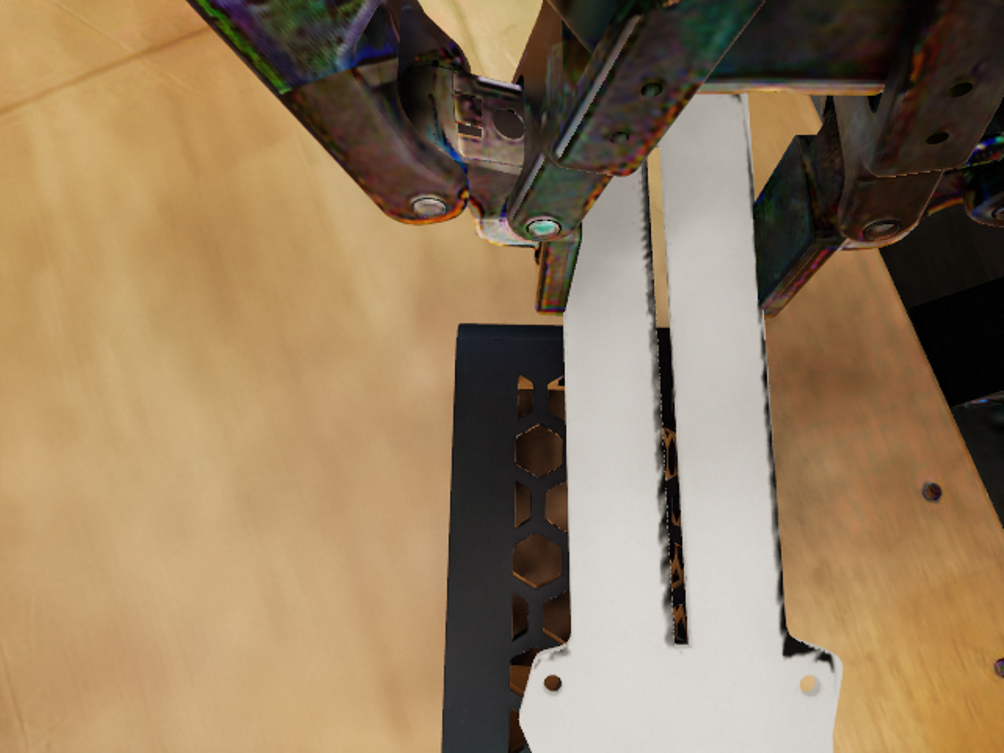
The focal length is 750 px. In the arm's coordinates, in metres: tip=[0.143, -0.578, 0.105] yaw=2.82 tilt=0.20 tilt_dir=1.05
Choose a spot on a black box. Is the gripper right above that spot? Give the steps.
Black box: pixel (483, 691)
Spot straight below the gripper: (589, 376)
Gap right in the image ≈ -0.041 m
Gap up in the image ≈ -0.102 m
Image right, in the arm's axes = (cos(yaw), sin(yaw)) = (cos(2.82), sin(2.82)) = (-0.949, 0.316)
Image up, in the arm's axes = (-sin(yaw), cos(yaw)) = (-0.316, -0.949)
Move = gap right × image right + gap up × image up = -0.041 × (-0.949, 0.316) + (-0.102) × (-0.316, -0.949) = (0.071, 0.084) m
Goal = tip + move = (0.143, -0.578) + (0.071, 0.084) = (0.214, -0.494) m
Distance to move = √(0.071² + 0.084²) = 0.110 m
Lined up (within 0.02 m)? 0.110 ≥ 0.02, so no
